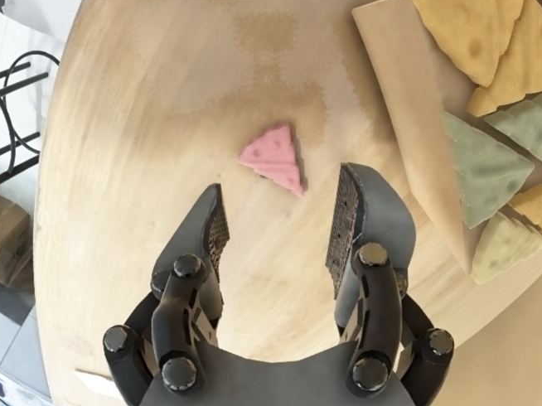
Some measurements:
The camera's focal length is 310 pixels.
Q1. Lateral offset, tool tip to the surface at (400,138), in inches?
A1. 2.9 inches right

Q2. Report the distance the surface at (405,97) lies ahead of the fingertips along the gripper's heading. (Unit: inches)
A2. 1.0 inches

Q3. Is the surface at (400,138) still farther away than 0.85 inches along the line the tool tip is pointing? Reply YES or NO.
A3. YES

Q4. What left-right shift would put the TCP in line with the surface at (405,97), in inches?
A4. 2.3 inches right

